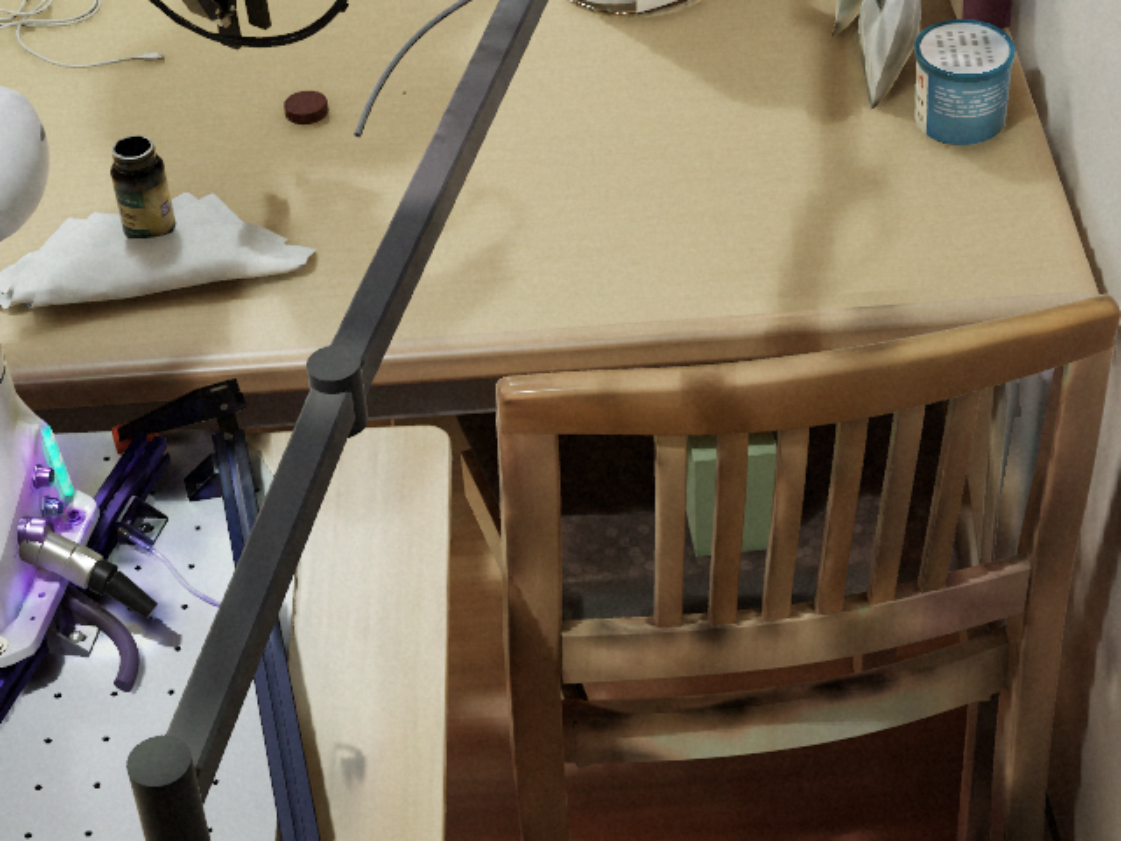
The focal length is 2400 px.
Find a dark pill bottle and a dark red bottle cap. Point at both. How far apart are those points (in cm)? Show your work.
Dark pill bottle: at (153, 190), depth ≈ 202.3 cm
Dark red bottle cap: at (316, 106), depth ≈ 220.2 cm
Difference across the image ≈ 15.2 cm
Depth difference = 220.2 - 202.3 = 17.9 cm
Total distance = sqrt(difference across the image^2 + depth difference^2) = sqrt(15.2^2 + 17.9^2) = 23.5 cm
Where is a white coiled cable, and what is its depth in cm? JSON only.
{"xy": [160, 56], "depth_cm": 229.2}
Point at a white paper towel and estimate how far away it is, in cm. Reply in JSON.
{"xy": [97, 256], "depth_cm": 202.7}
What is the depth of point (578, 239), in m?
2.049
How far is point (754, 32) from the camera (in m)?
2.275
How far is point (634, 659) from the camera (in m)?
2.001
